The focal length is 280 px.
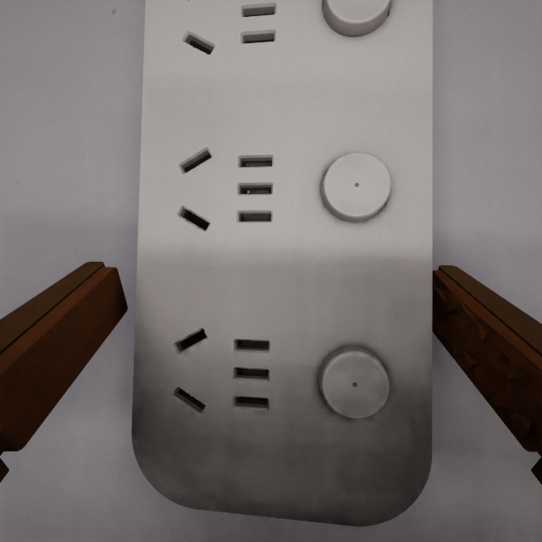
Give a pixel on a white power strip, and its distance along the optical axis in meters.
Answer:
[247,134], 0.064 meters

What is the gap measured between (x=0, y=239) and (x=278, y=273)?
0.365ft

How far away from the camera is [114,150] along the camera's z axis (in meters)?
0.101

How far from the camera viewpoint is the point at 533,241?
0.280ft

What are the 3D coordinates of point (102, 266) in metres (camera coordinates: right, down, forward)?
(-0.038, -0.001, 0.064)

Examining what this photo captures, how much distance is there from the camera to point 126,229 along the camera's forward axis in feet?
0.326

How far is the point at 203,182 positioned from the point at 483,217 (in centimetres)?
8.5

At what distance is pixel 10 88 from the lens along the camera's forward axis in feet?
0.347

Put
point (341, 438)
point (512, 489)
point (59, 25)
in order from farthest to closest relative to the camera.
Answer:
point (59, 25) → point (512, 489) → point (341, 438)

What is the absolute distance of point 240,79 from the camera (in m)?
0.065

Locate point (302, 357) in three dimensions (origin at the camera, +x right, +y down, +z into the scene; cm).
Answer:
(0.7, 1.9, 6.2)

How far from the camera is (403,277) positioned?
60 mm

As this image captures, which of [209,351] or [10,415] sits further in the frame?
[209,351]

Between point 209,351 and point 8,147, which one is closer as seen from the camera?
point 209,351

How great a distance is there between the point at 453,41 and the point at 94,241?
13.7cm

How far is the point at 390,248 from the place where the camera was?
6.0 cm

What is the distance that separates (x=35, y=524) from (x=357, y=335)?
13.3 centimetres

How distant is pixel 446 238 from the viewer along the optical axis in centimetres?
8.8
